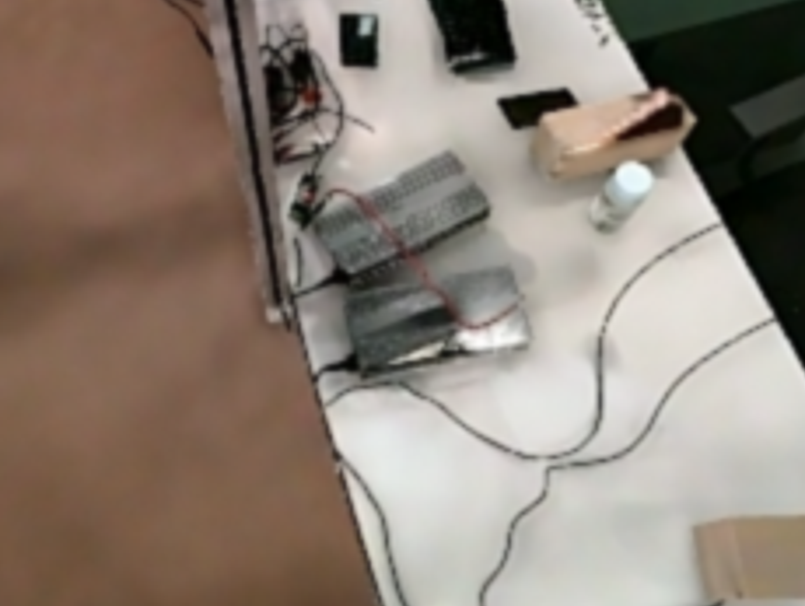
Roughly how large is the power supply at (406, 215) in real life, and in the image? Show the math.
Real span ≈ 26.6 cm
Opposite edges: (329, 254), (473, 182)
Span in pixels = √((473 − 329)² + (254 − 182)²) = 161 px
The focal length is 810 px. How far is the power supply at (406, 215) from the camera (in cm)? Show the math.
Depth = focal length × real span ÷ span in pixels = 810 × 26.6 ÷ 161 = 133.8 cm
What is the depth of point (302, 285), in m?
1.291
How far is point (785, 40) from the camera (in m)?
1.687
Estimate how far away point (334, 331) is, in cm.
125.8
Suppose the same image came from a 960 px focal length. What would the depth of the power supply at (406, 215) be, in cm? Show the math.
Depth = focal length × real span ÷ span in pixels = 960 × 26.6 ÷ 161 = 158.6 cm
